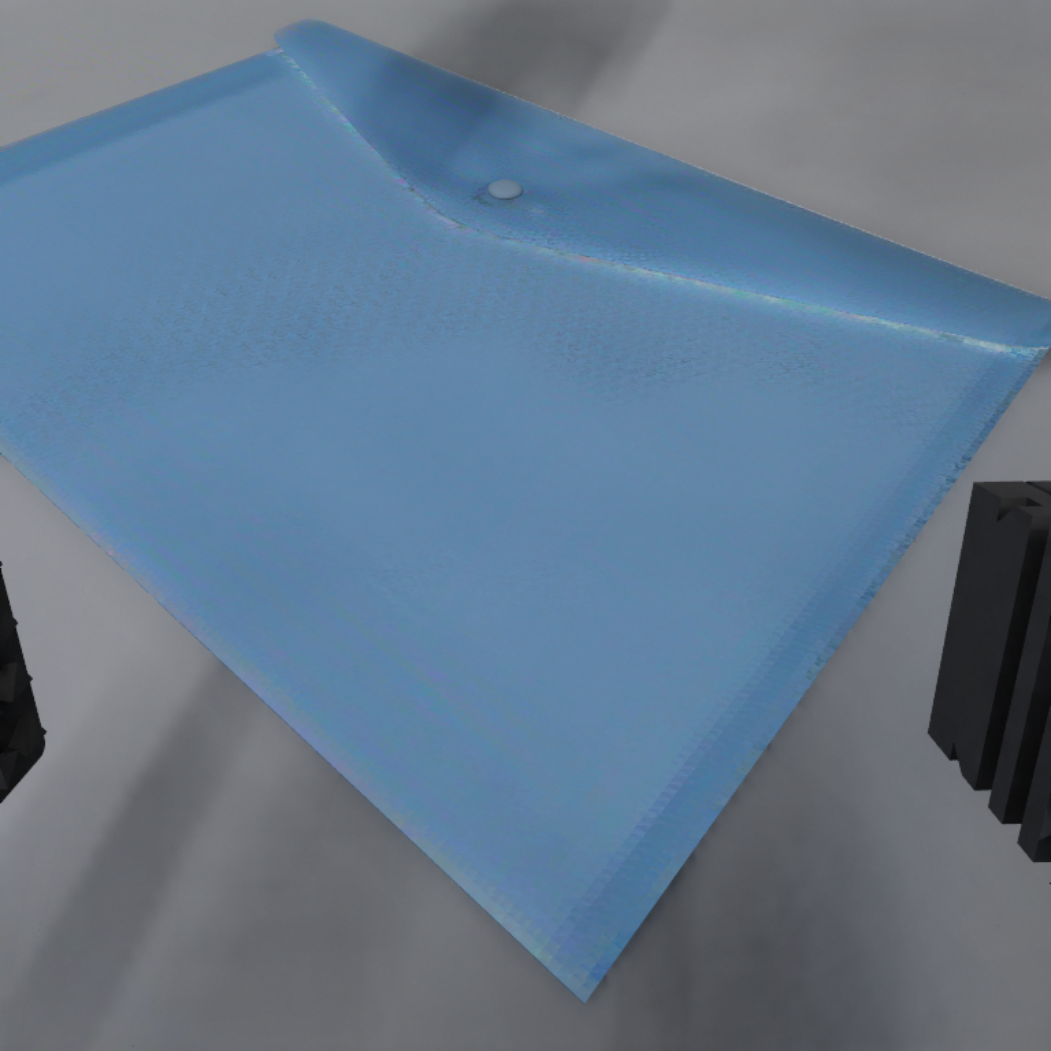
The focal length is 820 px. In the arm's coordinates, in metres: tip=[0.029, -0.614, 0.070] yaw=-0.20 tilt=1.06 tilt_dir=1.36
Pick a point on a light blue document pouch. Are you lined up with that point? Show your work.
Light blue document pouch: at (353, 426)
Where the gripper would land if lowered vertically: (504, 913)
Gap right in the image ≈ -0.037 m
Gap up in the image ≈ 0.117 m
Image right, in the arm's axes = (cos(yaw), sin(yaw)) = (cos(-0.20), sin(-0.20)) = (0.980, -0.199)
Image up, in the arm's axes = (-sin(yaw), cos(yaw)) = (0.199, 0.980)
Move = gap right · image right + gap up · image up = -0.037 · (0.980, -0.199) + 0.117 · (0.199, 0.980) = (-0.013, 0.122) m
New position = tip + move = (0.029, -0.614) + (-0.013, 0.122) = (0.016, -0.492) m
Length of the move = √((-0.013)² + 0.122²) = 0.123 m
Lined up (within 0.02 m)? 0.123 ≥ 0.02, so no
